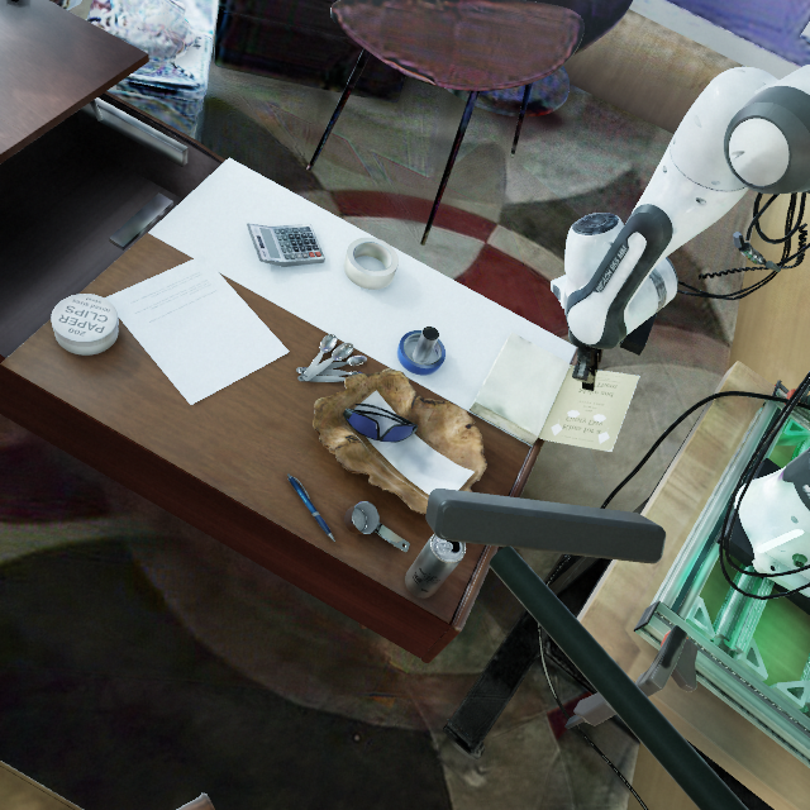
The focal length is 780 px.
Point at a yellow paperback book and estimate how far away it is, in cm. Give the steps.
Location: (533, 410)
Edge pixels: (487, 376), (622, 423)
Size in pixels = sqrt((622 - 487)^2 + (423 - 376)^2) = 143 px
Physical size ≈ 26.8 cm
Depth = focal length * physical size / size in pixels = 780 * 26.8 / 143 = 146.2 cm
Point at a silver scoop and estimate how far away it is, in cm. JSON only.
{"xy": [355, 515], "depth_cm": 129.6}
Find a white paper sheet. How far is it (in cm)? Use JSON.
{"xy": [170, 322], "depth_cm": 142.9}
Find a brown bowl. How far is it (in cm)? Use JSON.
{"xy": [356, 456], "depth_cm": 133.1}
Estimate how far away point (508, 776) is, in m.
1.541
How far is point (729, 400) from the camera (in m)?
1.244
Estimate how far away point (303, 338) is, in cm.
148.6
